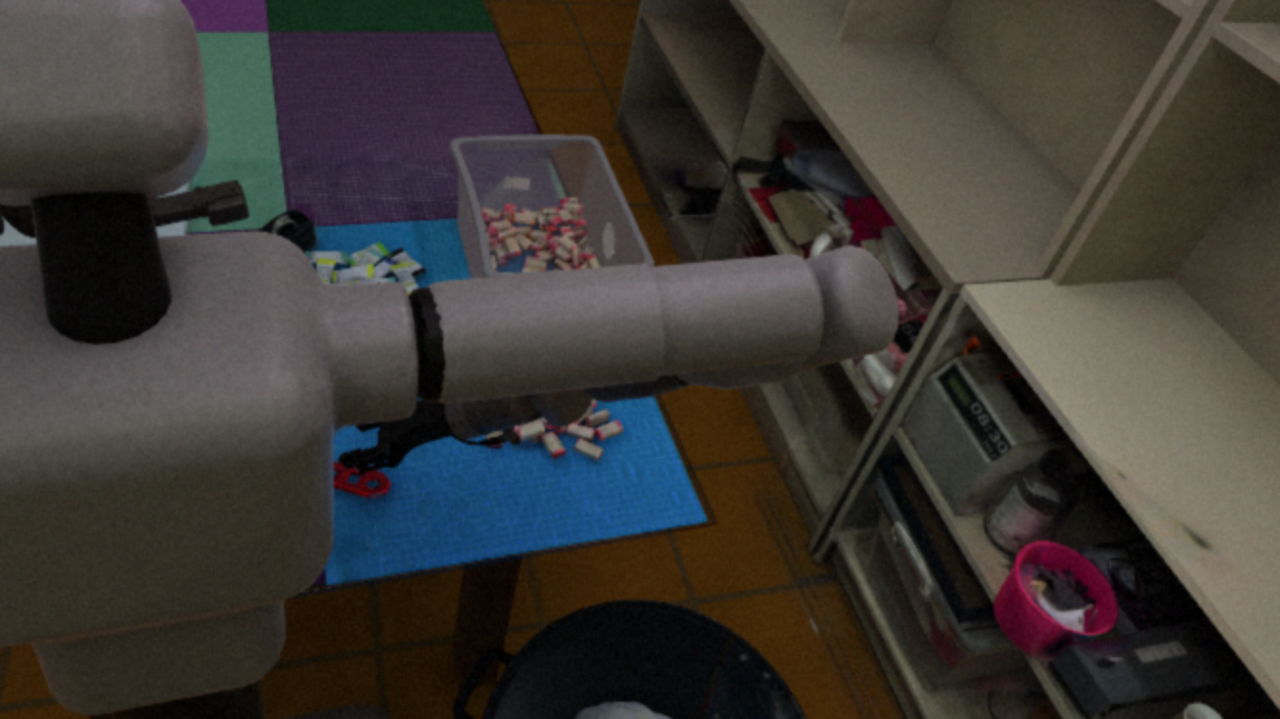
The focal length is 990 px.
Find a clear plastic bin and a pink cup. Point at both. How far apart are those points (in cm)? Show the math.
Clear plastic bin: pixel (501, 177), depth ≈ 152.2 cm
Pink cup: pixel (1054, 581), depth ≈ 153.0 cm
Difference across the image ≈ 105.9 cm
Depth difference = 153.0 - 152.2 = 0.8 cm
Total distance = √(difference across the image² + depth difference²) = √(105.9² + 0.8²) = 105.9 cm
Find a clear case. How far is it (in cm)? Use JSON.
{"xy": [893, 541], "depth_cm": 186.4}
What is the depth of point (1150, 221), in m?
1.612
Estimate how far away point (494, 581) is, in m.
1.576
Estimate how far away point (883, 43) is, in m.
2.289
